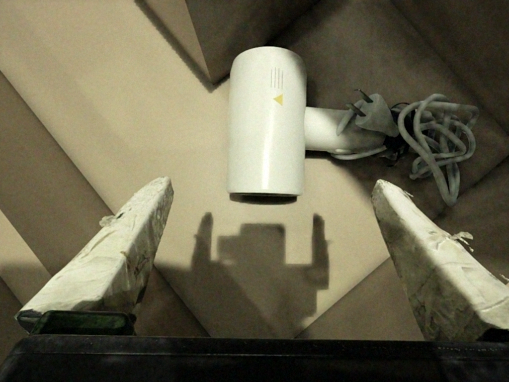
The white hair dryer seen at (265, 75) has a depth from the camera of 0.210 m.
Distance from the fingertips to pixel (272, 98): 0.105 m.
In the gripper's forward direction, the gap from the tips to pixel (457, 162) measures 0.135 m.
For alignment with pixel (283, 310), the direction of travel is right.
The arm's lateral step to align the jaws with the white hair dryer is 0.002 m to the left.
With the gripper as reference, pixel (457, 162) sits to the right.
